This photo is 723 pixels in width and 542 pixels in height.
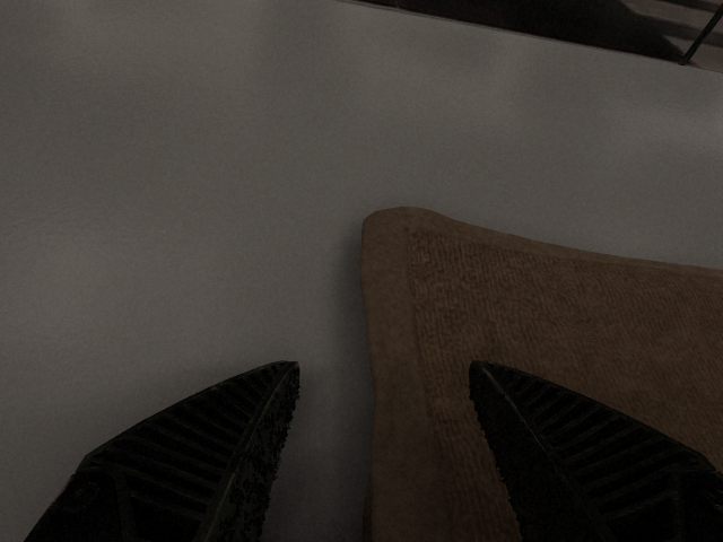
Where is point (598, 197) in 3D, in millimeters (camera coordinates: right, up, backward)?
(125, 39, -241)

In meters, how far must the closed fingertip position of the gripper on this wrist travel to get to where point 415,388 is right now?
0.013

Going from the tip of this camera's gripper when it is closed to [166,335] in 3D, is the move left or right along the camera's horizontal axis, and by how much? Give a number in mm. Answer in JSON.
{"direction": "left", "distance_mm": 66}

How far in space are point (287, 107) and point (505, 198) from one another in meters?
0.120

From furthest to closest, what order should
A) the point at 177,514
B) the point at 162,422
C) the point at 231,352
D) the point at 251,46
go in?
the point at 251,46
the point at 231,352
the point at 162,422
the point at 177,514

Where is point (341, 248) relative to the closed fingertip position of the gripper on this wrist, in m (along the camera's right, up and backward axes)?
(-0.014, 0.036, -0.052)

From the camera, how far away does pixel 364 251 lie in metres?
0.164

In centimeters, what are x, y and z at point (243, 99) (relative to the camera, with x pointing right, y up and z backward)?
(-6.0, 8.7, -23.3)

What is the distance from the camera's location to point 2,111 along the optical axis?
0.191 metres

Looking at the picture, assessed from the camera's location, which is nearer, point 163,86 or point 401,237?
point 401,237

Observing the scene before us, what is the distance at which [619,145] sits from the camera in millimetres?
285

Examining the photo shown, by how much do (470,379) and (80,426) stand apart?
0.103 metres

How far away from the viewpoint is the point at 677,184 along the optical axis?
0.267m

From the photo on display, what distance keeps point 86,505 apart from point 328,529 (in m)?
0.064

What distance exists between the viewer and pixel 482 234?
0.184 meters

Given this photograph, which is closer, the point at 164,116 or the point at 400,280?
the point at 400,280

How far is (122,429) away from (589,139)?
0.287 meters

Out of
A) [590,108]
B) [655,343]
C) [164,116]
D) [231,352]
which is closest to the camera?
[231,352]

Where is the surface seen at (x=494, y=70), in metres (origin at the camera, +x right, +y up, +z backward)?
(0.093, 0.140, -0.319)

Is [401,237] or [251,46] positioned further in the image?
[251,46]

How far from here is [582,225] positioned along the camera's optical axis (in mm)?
222

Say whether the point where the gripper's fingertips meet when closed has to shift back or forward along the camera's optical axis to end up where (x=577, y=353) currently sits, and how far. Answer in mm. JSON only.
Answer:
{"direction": "forward", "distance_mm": 29}

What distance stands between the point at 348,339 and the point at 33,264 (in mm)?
105

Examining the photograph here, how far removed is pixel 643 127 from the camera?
0.309m

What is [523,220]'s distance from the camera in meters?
0.215

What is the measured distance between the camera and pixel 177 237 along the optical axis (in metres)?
0.167

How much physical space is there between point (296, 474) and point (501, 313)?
0.088m
